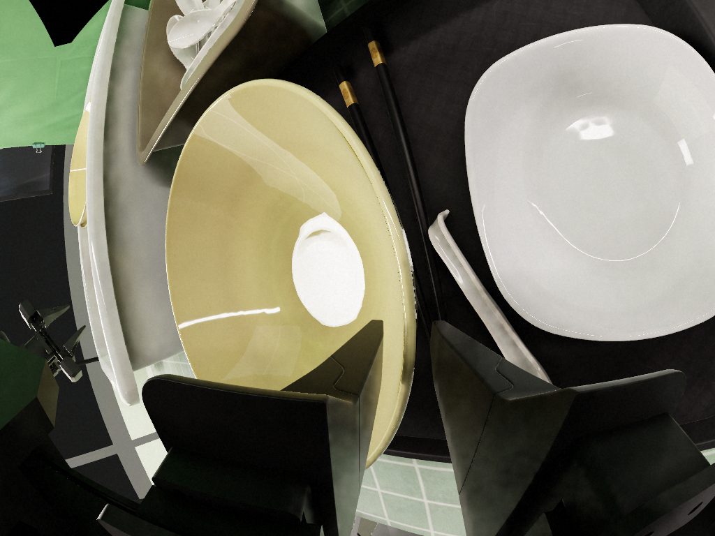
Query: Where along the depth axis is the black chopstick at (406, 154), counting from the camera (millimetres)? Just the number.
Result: 171
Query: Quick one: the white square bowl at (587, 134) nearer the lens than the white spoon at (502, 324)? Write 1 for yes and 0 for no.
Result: 1
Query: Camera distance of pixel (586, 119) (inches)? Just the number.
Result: 4.3
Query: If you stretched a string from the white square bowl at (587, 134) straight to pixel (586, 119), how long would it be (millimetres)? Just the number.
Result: 7
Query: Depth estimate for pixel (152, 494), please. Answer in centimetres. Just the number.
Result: 3.5
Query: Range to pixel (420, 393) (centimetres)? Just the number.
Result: 19.3
